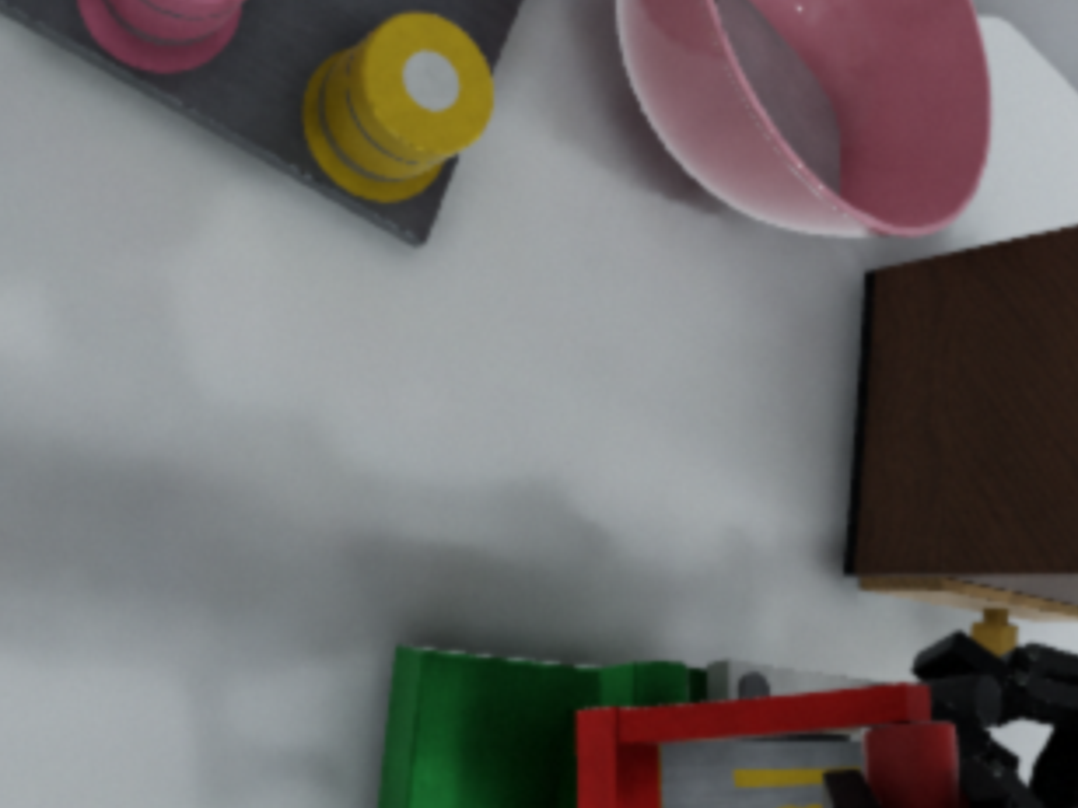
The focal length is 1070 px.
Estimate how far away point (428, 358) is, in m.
0.28
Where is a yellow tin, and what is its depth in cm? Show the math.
Position in the image: (428, 113)
Opposite edges: (331, 146), (478, 49)
Apparent span = √((478 - 331)² + (146 - 49)²) = 176 px
Real span ≈ 4.5 cm
Depth = focal length · real span / apparent span = 1070 · 4.5 / 176 = 27.4 cm
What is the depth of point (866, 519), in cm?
38.5
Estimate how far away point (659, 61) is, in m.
0.29
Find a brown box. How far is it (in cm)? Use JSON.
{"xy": [1055, 369], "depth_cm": 33.9}
